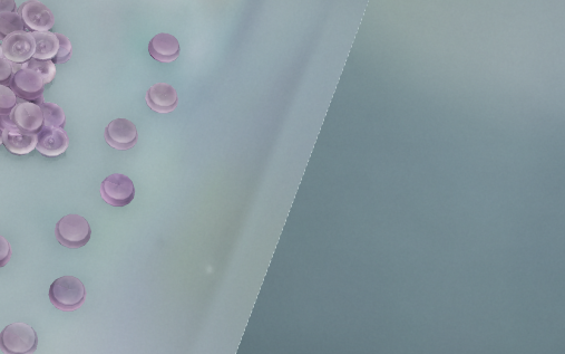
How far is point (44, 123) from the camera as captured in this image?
13.00 inches

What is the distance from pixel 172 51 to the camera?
0.359 metres

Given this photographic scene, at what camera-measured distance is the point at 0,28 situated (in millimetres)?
344

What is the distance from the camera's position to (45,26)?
344 millimetres

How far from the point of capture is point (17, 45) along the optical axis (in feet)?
1.108

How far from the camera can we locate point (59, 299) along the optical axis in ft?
0.995

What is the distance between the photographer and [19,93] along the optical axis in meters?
0.331
